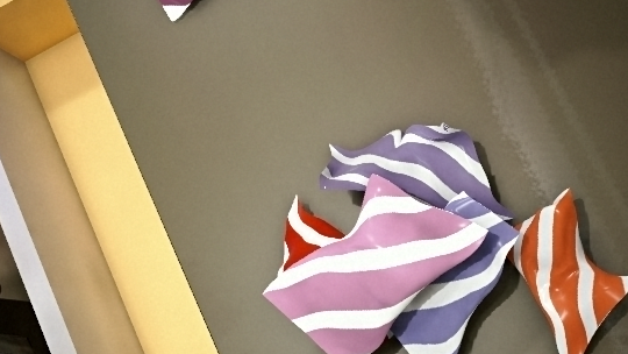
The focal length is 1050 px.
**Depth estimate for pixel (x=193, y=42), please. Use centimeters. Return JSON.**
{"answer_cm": 75.0}

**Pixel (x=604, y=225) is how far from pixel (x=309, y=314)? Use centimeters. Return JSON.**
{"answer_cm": 19.4}

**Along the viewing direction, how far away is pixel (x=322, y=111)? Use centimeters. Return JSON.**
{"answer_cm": 71.9}

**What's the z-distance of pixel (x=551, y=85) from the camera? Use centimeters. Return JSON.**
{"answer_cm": 68.7}

